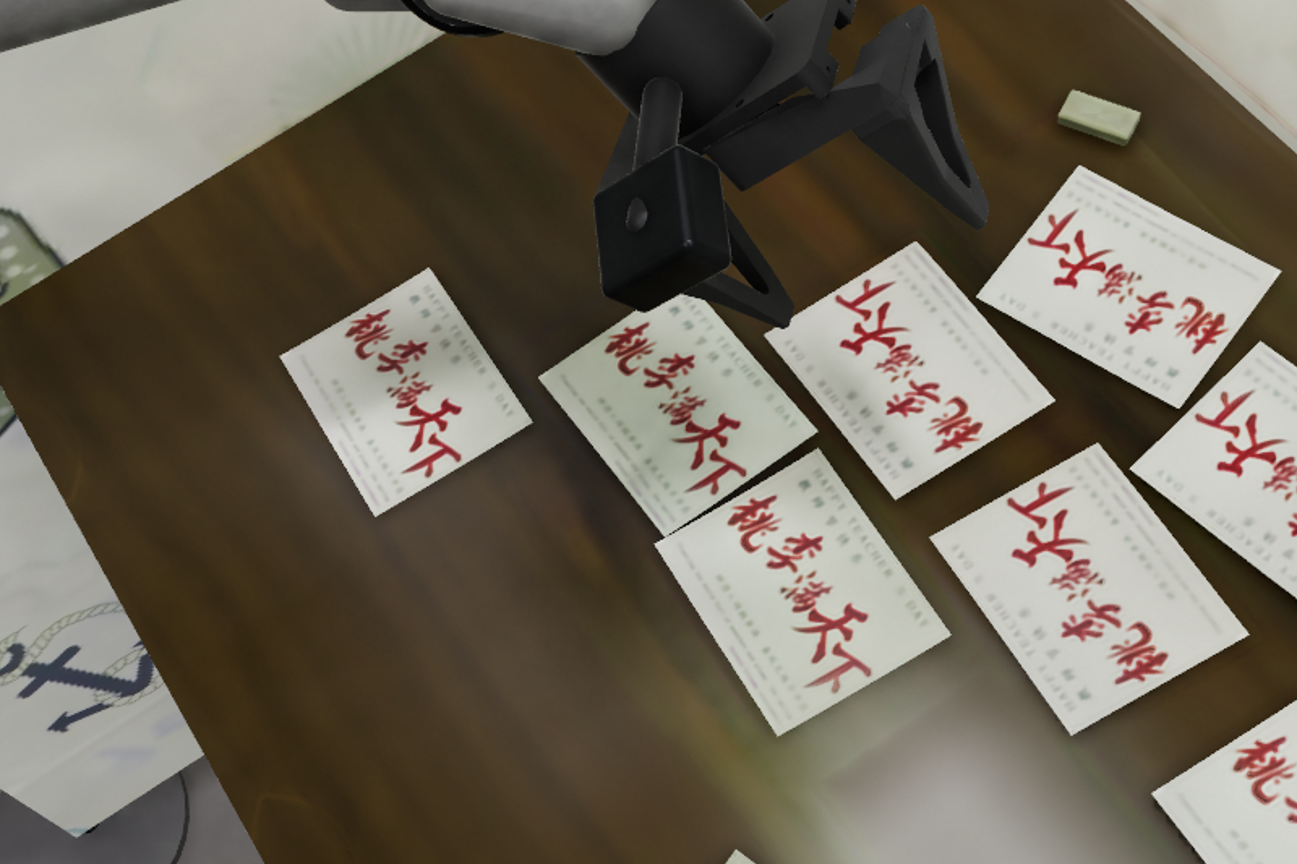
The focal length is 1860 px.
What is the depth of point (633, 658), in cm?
85.1
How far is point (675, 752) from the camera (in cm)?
82.7
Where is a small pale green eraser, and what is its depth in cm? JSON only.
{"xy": [1101, 120], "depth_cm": 92.4}
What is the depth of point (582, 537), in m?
0.883
